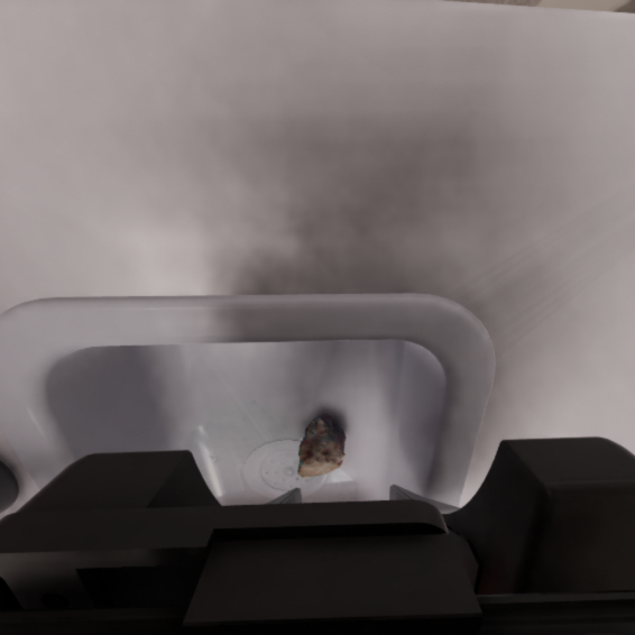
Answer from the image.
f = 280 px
Set the gripper width for the grey brown rock: how wide is it?
1.1 inches
what is distance of the grey brown rock to the camera
6.7 inches
